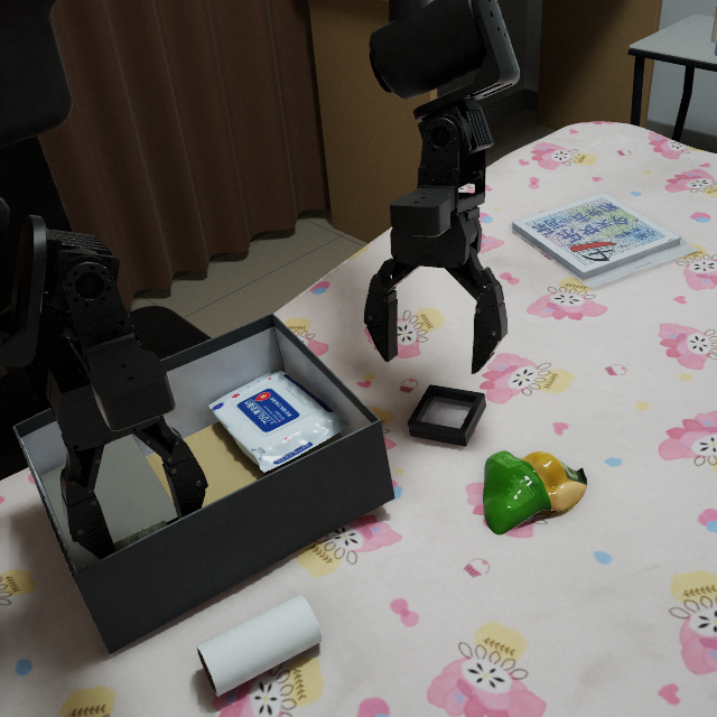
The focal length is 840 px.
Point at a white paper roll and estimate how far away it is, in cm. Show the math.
Pixel: (225, 666)
Endpoints: (205, 672), (314, 617)
Span in the image = √((314 − 205)² + (672 − 617)²) = 122 px
Real span ≈ 10.7 cm
Distance from the camera = focal length × real span / span in the image = 840 × 10.7 / 122 = 73.7 cm
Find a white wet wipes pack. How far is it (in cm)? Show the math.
Pixel: (289, 418)
Endpoints: (236, 441), (313, 395)
Span in the image = √((313 − 236)² + (441 − 395)²) = 90 px
Real span ≈ 10.0 cm
Distance from the camera = focal length × real span / span in the image = 840 × 10.0 / 90 = 93.3 cm
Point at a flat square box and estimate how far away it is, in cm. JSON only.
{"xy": [579, 242], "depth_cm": 119.2}
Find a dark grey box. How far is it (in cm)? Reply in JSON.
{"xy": [158, 565], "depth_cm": 73.2}
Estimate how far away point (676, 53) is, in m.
2.10
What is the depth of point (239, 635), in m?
0.71
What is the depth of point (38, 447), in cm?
88.8
